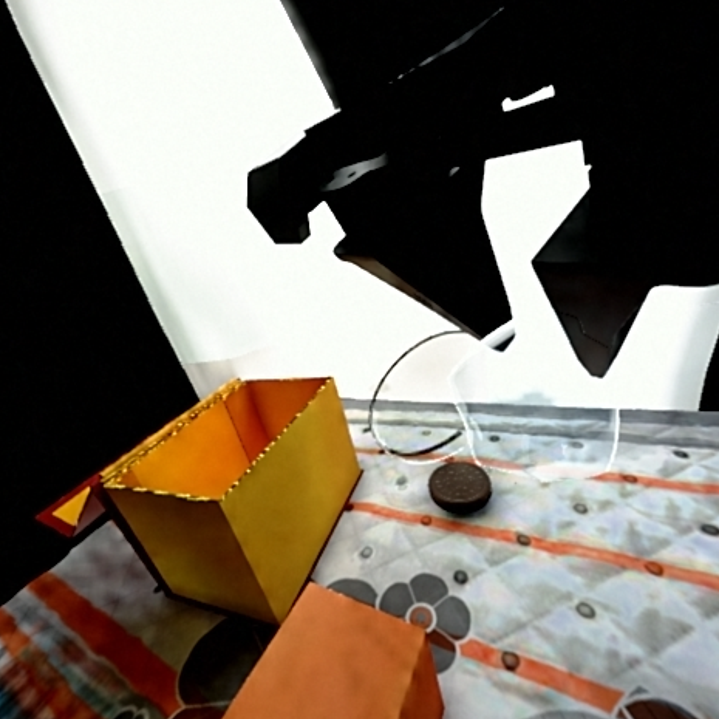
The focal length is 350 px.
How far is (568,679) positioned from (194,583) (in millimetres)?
210

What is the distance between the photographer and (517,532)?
22.8cm

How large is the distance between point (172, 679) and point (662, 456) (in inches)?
13.78

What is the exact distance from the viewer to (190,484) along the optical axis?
25.9 centimetres

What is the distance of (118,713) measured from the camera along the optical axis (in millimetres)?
185

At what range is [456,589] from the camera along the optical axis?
0.670ft

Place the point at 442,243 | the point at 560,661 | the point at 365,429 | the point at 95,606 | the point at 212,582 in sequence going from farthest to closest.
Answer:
the point at 365,429 → the point at 95,606 → the point at 212,582 → the point at 560,661 → the point at 442,243

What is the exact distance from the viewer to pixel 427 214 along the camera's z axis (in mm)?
112

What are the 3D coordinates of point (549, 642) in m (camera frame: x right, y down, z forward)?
(0.094, 0.139, 0.171)

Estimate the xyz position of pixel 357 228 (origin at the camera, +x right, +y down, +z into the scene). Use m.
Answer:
(0.000, -0.043, 0.116)

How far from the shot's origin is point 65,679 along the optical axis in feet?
0.679

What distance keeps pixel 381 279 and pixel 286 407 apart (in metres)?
0.215

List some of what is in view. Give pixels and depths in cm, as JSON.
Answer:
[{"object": "box", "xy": [276, 509], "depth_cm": 20.7}, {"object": "dark brown round biscuit", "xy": [453, 486], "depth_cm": 26.4}]

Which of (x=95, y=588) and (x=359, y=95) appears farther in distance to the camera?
(x=95, y=588)

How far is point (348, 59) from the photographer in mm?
63

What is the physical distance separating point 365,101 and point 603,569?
0.822 ft

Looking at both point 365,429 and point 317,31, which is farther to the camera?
point 365,429

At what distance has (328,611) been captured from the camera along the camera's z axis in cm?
15.2
